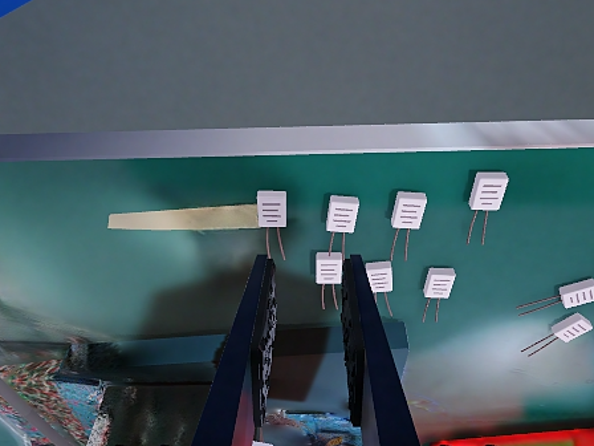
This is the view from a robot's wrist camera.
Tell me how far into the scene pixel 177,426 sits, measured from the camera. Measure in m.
0.224 metres

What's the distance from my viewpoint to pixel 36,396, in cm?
25.2 centimetres

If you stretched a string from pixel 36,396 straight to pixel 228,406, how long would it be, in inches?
7.7 inches

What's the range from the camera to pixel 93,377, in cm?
24.2 centimetres

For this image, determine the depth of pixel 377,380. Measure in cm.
10.9 centimetres

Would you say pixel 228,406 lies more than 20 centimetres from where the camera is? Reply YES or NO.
NO

